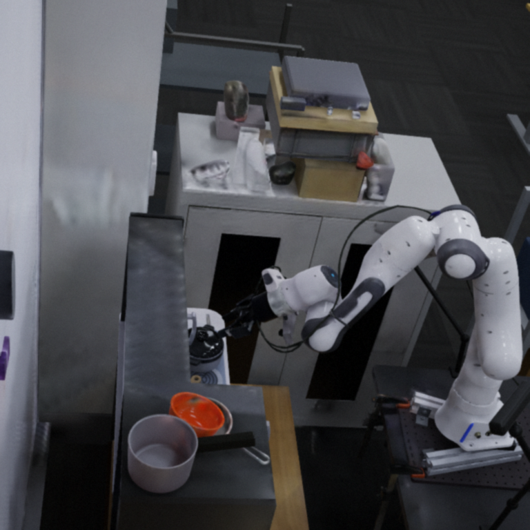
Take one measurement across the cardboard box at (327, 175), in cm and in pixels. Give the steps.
Real size ≈ 12.4 cm
Edge pixels: (326, 199), (329, 160)
Size in the image = sqrt((329 - 326)^2 + (199 - 160)^2) = 39 px
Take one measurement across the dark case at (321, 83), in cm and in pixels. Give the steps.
Real size ≈ 24.9 cm
Edge pixels: (284, 79), (366, 88)
Size in the image = sqrt((366 - 284)^2 + (88 - 79)^2) = 82 px
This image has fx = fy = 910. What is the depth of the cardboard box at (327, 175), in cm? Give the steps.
Depth = focal length * real size / size in the image = 910 * 12.4 / 39 = 289.3 cm
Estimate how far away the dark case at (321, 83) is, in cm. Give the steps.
Depth = focal length * real size / size in the image = 910 * 24.9 / 82 = 276.3 cm
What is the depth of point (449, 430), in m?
2.501
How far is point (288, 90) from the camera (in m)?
2.741
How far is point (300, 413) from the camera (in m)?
3.477
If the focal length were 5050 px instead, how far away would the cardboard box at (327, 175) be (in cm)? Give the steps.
Depth = focal length * real size / size in the image = 5050 * 12.4 / 39 = 1605.6 cm
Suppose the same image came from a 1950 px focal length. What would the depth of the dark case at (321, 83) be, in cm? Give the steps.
Depth = focal length * real size / size in the image = 1950 * 24.9 / 82 = 592.1 cm
